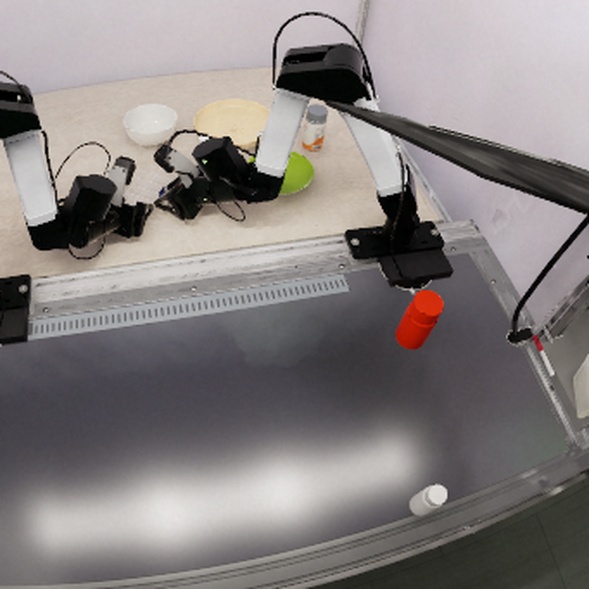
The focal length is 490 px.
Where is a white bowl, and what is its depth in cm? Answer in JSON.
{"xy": [152, 126], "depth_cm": 114.3}
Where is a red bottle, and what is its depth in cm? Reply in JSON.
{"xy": [424, 318], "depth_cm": 73.7}
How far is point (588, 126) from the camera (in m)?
0.661
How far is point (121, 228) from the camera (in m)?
0.883
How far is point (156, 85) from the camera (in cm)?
129.7
